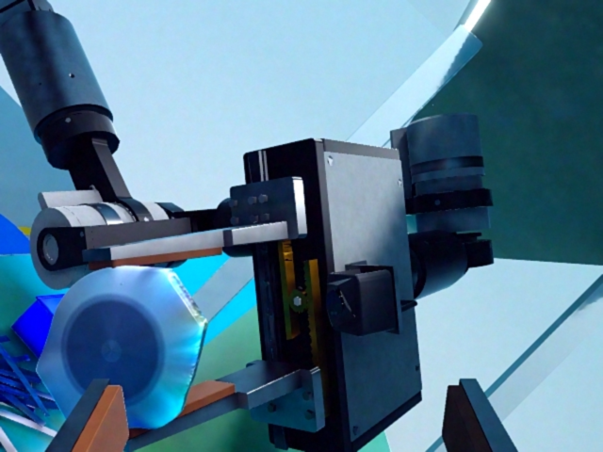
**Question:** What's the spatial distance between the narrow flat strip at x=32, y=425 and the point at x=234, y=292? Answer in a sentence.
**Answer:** The Euclidean distance from the narrow flat strip at x=32, y=425 to the point at x=234, y=292 measures 10 inches.

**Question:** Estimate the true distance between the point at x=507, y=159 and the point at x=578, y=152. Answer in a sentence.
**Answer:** The real-world distance between the point at x=507, y=159 and the point at x=578, y=152 is approximately 8 inches.

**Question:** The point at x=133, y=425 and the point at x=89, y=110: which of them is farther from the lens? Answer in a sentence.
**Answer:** Ranking the point at x=133, y=425 and the point at x=89, y=110 by depth, the farther comes out as the point at x=89, y=110.

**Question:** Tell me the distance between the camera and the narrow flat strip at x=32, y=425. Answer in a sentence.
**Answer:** From where the picture was taken, the narrow flat strip at x=32, y=425 is about 19 inches away.

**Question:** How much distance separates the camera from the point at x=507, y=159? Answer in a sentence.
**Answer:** The distance from the camera to the point at x=507, y=159 comes out to 34 inches.

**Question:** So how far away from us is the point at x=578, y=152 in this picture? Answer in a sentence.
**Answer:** From the lens, the point at x=578, y=152 is about 26 inches away.

